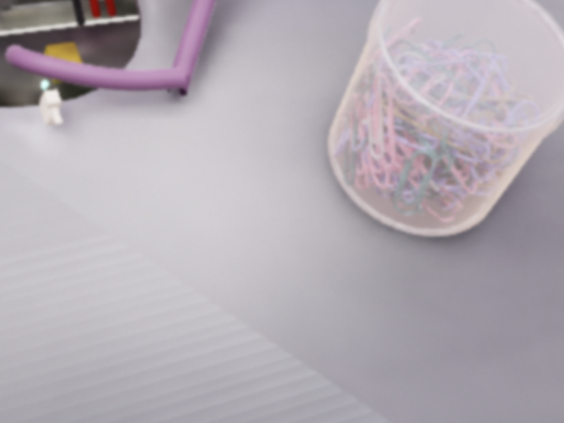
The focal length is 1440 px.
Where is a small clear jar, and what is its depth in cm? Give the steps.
Pixel: (420, 186)
Opposite edges: (336, 113), (497, 199)
Size in pixels = √((497 - 336)² + (199 - 113)²) = 183 px
Physical size ≈ 5.4 cm
Depth = focal length · physical size / size in pixels = 1440 · 5.4 / 183 = 42.5 cm
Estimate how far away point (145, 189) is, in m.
0.419
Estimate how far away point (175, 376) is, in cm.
38.5
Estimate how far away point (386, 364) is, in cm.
40.5
